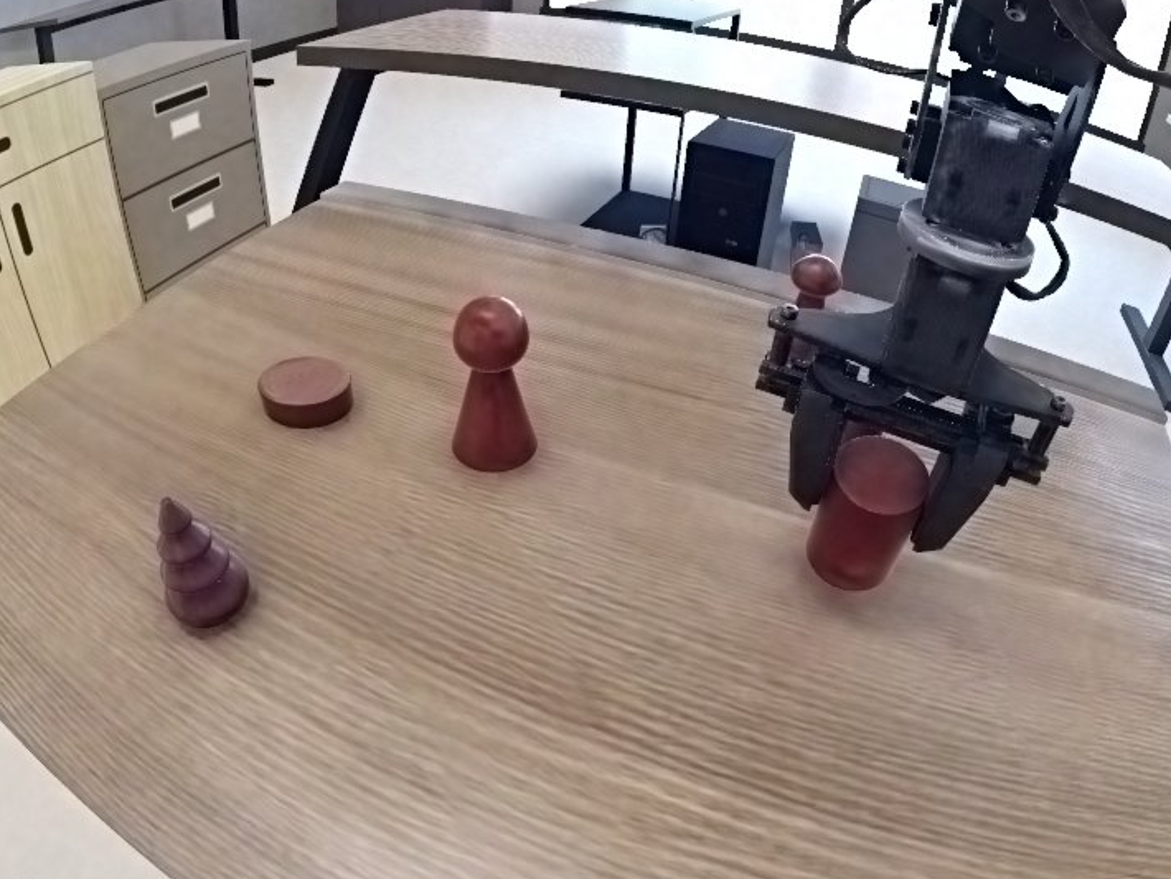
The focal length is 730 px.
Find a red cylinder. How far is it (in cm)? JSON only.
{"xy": [851, 538], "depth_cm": 23.3}
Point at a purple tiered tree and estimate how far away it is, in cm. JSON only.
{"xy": [187, 554], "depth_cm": 20.9}
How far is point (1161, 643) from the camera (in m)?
0.24
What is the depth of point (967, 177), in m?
0.17
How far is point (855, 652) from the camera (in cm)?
24.3
